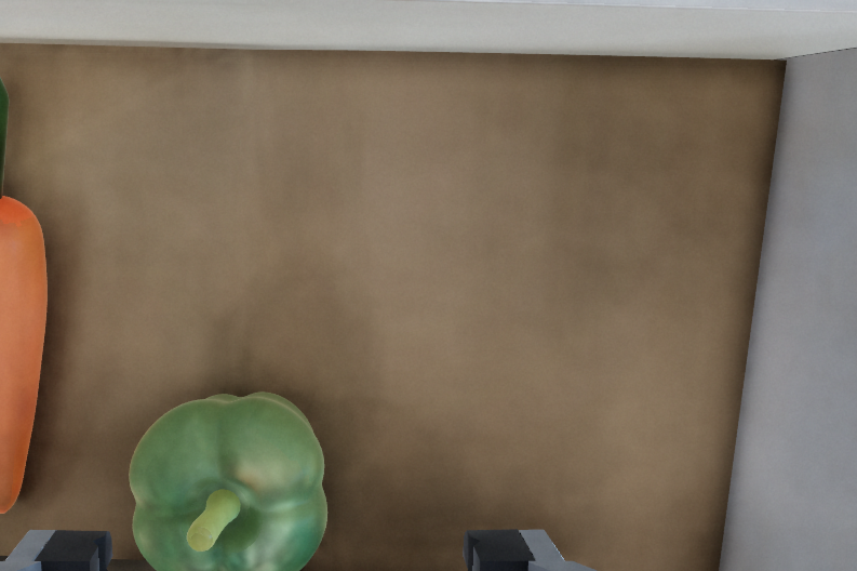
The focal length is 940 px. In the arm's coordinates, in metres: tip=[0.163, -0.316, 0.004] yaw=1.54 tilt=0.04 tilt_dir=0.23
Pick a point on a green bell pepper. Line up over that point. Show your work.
Green bell pepper: pixel (241, 531)
Spot straight below the gripper: (290, 488)
Gap right in the picture ≈ -0.012 m
Gap up in the picture ≈ -0.011 m
Picture right, in the arm's axes = (cos(yaw), sin(yaw)) = (cos(1.54), sin(1.54)) = (0.031, 1.000)
Picture up, in the arm's axes = (-sin(yaw), cos(yaw)) = (-1.000, 0.031)
Move = gap right × picture right + gap up × picture up = -0.012 × (0.031, 1.000) + (-0.011) × (-1.000, 0.031) = (0.011, -0.012) m
Goal = tip + move = (0.163, -0.316) + (0.011, -0.012) = (0.174, -0.328) m
Length of the move = √(0.011² + (-0.012)²) = 0.016 m
Lined up already (within 0.02 m)? 0.016 < 0.02, so yes
